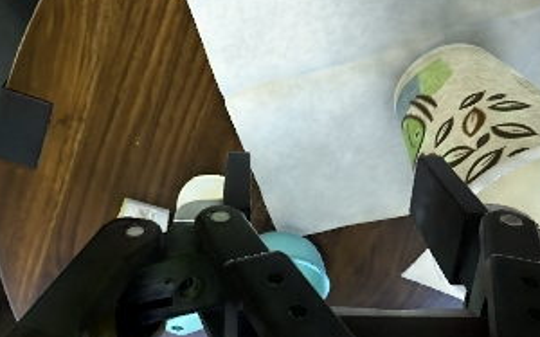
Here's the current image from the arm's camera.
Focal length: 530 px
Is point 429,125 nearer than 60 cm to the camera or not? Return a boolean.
true

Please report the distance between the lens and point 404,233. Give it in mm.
Seen from the camera, point 404,233 lies at a depth of 368 mm.

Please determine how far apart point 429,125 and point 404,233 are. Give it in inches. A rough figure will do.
Measured point to point, point 429,125 and point 404,233 are 6 in apart.

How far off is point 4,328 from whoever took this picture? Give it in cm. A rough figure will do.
From the lens, point 4,328 is about 128 cm away.

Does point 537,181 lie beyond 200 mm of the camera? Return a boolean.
true

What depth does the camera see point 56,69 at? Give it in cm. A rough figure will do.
Seen from the camera, point 56,69 lies at a depth of 28 cm.

